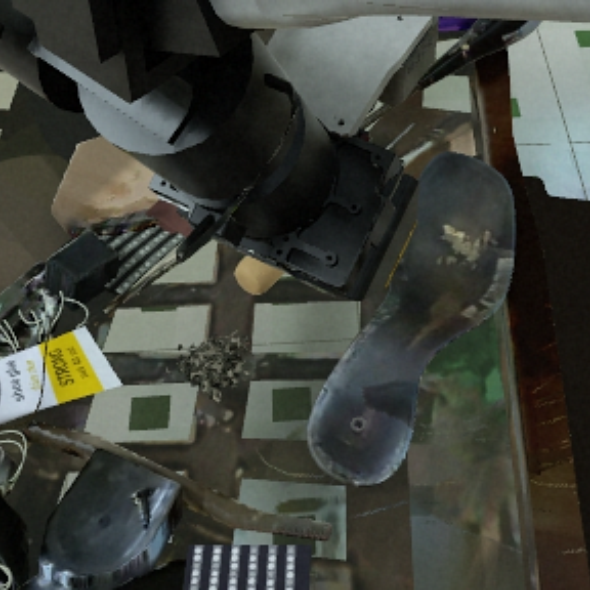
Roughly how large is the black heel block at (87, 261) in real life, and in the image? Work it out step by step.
Real span ≈ 4.2 cm
Endpoints: (55, 294), (106, 243)
Span in pixels = √((106 - 55)² + (294 - 243)²) = 72 px
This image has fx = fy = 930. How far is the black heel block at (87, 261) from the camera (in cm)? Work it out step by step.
Distance from the camera = focal length × real span / span in pixels = 930 × 4.2 / 72 = 54.2 cm
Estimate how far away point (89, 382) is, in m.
0.498
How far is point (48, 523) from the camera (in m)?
0.439
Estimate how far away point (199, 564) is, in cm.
43.0
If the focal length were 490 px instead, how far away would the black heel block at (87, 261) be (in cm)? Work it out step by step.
Distance from the camera = focal length × real span / span in pixels = 490 × 4.2 / 72 = 28.6 cm
